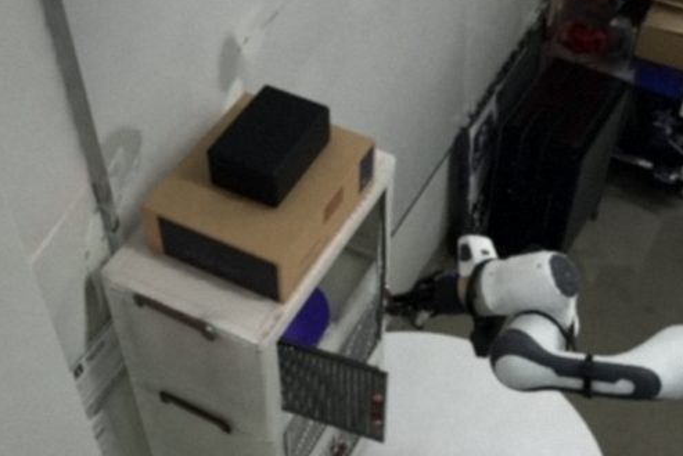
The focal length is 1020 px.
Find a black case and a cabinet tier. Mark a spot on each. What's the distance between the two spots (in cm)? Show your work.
Black case: pixel (275, 125), depth ≈ 157.6 cm
Cabinet tier: pixel (198, 438), depth ≈ 188.7 cm
Difference in the image plane ≈ 54.0 cm
Depth difference = 188.7 − 157.6 = 31.1 cm
Distance = √(difference in the image plane² + depth difference²) = √(54.0² + 31.1²) = 62.3 cm
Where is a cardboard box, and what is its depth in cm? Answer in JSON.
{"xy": [265, 252], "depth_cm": 151.9}
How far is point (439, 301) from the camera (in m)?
1.67
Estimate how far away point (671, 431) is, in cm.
333.3
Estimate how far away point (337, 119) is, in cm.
231.4
